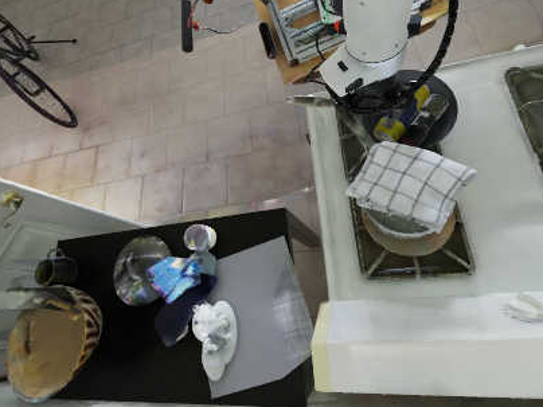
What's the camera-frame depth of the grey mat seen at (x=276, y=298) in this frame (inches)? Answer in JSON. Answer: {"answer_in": 36.6}
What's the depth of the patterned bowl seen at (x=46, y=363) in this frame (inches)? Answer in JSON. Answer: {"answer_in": 39.4}
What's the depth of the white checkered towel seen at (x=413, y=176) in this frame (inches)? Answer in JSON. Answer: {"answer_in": 21.7}
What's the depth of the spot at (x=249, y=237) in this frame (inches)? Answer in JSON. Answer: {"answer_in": 39.0}
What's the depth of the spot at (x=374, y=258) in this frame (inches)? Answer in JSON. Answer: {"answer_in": 28.8}
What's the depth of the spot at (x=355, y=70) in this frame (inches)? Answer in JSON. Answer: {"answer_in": 17.8}
